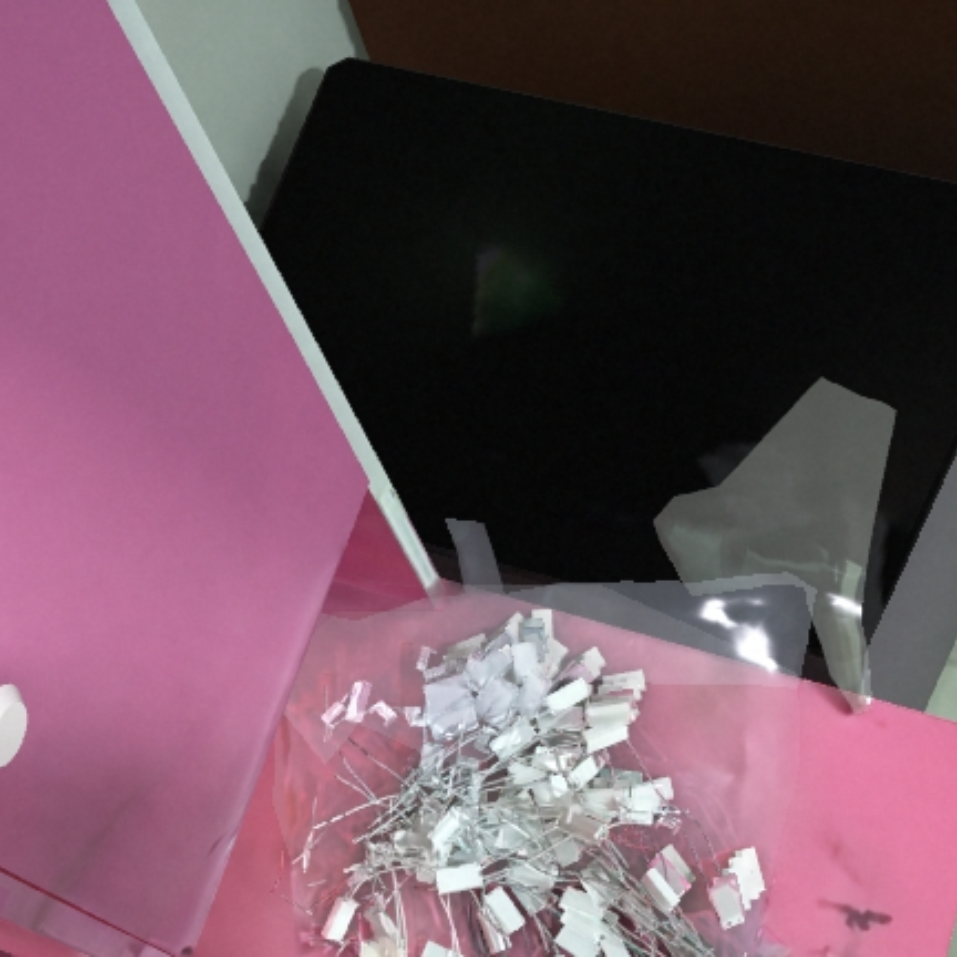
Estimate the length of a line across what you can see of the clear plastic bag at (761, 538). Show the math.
Actual size ≈ 10.5 cm
Edge pixels: (655, 529), (867, 547)
Size in the image = √((867 − 655)² + (547 − 529)²) = 213 px
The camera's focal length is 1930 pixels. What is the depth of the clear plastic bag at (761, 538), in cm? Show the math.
Distance from the camera = focal length × actual size / size in the image = 1930 × 10.5 / 213 = 95.1 cm
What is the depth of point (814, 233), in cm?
105.9
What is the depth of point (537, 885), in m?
0.915
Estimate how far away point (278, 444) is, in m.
0.715
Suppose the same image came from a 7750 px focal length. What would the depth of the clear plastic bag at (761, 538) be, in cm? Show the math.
Distance from the camera = focal length × actual size / size in the image = 7750 × 10.5 / 213 = 382.0 cm
